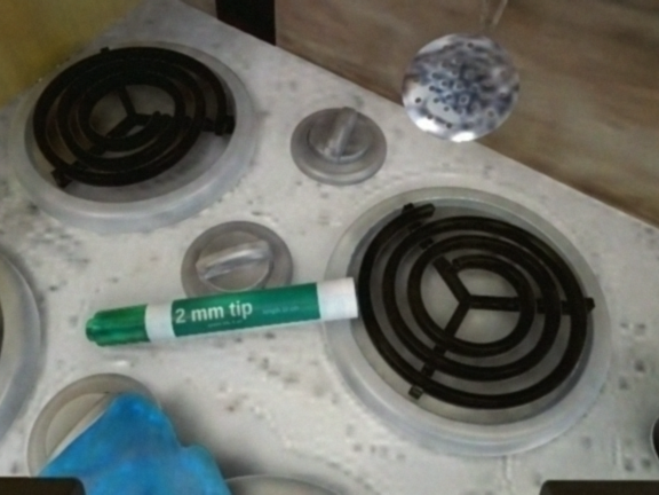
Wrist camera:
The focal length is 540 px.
I'm curious how wide the silver slotted ladle at 476,115 is. No need to be exact. Spell it out. Answer: two inches
How far is the silver slotted ladle at 476,115 from me, looking through this camera? No need to be exact. Spell it out. Answer: ten inches
What is the Euclidean distance between the silver slotted ladle at 476,115 and the stove knob at 235,270? No need to be exact. Spell it out. Answer: five inches
